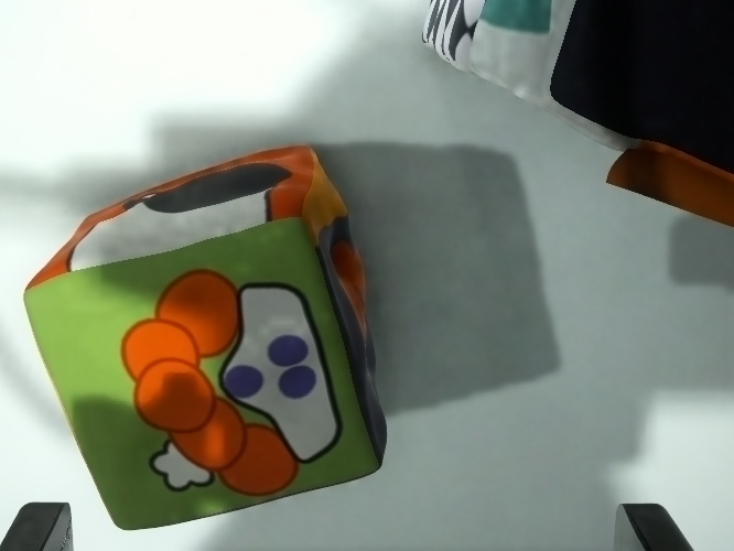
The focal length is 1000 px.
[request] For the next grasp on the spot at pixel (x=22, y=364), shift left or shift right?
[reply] Left.
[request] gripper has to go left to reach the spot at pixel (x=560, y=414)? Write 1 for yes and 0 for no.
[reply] 0
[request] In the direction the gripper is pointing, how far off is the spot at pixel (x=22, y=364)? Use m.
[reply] 0.167 meters.
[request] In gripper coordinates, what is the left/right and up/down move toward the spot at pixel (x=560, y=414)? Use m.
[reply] Right 0.081 meters, down 0.058 meters.
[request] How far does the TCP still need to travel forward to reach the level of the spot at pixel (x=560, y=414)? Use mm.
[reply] 166 millimeters.
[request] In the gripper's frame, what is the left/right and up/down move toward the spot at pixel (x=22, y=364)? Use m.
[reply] Left 0.104 meters, down 0.040 meters.
